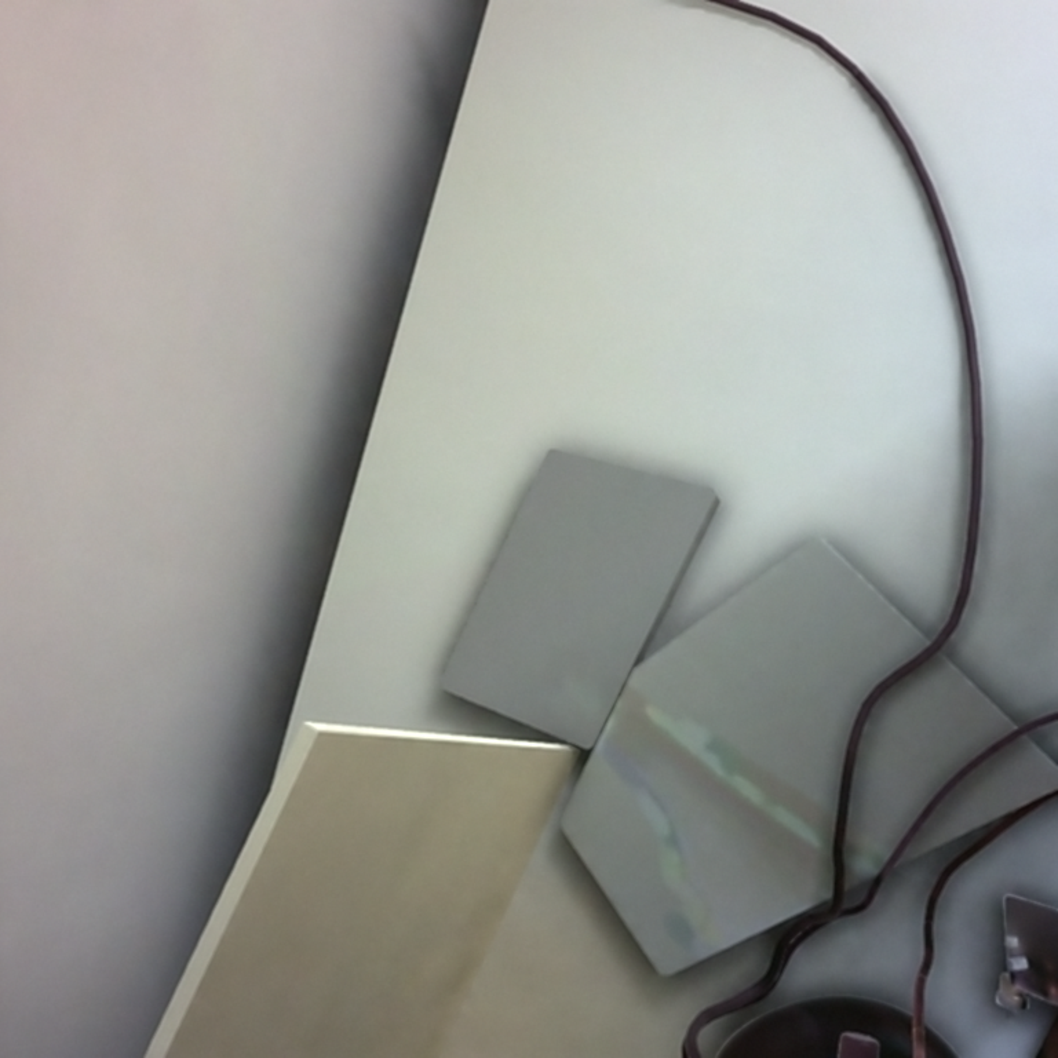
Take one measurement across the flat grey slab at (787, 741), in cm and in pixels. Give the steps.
True span ≈ 16.7 cm
Edge pixels: (596, 881), (927, 640)
Span in the image = √((927 - 596)² + (881 - 640)²) = 409 px
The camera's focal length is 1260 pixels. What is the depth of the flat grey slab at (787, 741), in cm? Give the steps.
Depth = focal length · true span / span in the image = 1260 · 16.7 / 409 = 51.4 cm
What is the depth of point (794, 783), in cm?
50.9
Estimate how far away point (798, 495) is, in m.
0.55
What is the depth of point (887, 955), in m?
0.50
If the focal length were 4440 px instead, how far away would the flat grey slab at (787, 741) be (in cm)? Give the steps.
Depth = focal length · true span / span in the image = 4440 · 16.7 / 409 = 181.3 cm
